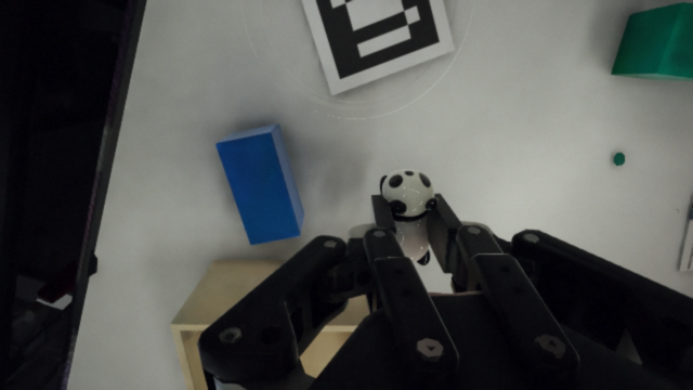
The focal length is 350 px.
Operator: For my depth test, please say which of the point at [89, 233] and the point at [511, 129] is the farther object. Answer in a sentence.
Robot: Between the point at [89, 233] and the point at [511, 129], the more distant from the lens is the point at [89, 233].
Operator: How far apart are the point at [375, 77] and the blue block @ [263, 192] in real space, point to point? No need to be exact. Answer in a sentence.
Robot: Going straight from the point at [375, 77] to the blue block @ [263, 192] covers 0.09 meters.
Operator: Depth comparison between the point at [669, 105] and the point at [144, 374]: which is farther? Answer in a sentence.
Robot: For the point at [669, 105] versus the point at [144, 374], the deeper object is the point at [144, 374].
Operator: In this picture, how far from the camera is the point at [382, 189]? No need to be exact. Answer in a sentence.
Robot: The distance from the camera to the point at [382, 189] is 0.16 meters.
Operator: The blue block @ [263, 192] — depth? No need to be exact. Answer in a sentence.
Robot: Looking through the camera, the blue block @ [263, 192] is about 0.19 meters away.
